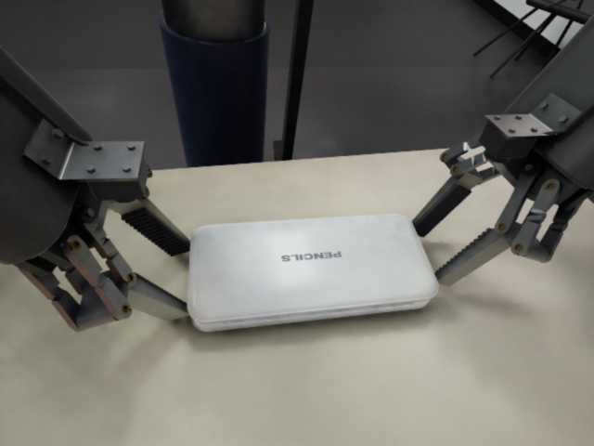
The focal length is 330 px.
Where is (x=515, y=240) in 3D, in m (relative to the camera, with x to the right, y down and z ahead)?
(0.149, 0.012, 0.226)

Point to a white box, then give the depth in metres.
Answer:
(237, 290), 0.253 metres

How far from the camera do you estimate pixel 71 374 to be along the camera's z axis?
9.09 inches

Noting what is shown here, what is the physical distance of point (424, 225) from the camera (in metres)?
0.32

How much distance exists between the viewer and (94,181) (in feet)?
0.52

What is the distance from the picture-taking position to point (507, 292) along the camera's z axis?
31.4cm

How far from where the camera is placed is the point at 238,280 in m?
0.26

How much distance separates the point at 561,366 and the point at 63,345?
0.39 meters

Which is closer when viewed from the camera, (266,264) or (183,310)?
(183,310)

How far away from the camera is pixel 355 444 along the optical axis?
0.23 meters

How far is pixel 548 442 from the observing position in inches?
9.46

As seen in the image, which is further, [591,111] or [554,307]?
[554,307]

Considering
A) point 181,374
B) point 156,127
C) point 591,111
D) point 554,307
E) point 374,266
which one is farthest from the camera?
point 156,127

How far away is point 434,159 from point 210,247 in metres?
0.30

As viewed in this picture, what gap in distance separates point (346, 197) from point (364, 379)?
18.4 cm

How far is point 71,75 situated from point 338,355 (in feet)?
6.80

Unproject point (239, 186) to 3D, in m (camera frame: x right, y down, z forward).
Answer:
(-0.061, -0.039, 0.355)

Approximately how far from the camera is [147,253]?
11.59 inches
